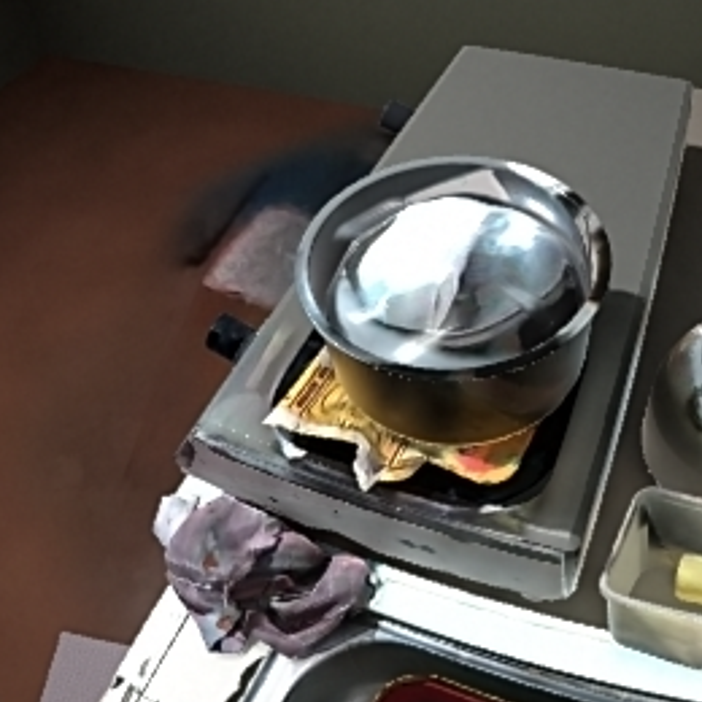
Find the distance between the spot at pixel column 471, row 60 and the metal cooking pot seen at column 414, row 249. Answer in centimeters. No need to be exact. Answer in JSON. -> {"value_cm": 50}
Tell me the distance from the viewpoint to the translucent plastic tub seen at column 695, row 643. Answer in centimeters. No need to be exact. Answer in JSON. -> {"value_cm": 50}
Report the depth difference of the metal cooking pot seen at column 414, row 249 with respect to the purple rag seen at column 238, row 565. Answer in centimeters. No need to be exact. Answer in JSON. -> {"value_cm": -8}
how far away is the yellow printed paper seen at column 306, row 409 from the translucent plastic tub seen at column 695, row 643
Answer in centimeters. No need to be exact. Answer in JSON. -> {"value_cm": 35}
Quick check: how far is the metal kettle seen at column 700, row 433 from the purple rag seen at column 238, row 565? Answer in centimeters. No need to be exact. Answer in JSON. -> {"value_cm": 40}
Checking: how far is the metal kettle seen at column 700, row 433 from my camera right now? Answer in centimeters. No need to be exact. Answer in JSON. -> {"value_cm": 57}
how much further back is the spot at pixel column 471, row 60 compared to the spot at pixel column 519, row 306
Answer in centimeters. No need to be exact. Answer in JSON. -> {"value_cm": 42}
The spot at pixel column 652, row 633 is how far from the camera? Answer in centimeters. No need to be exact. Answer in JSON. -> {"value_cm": 52}
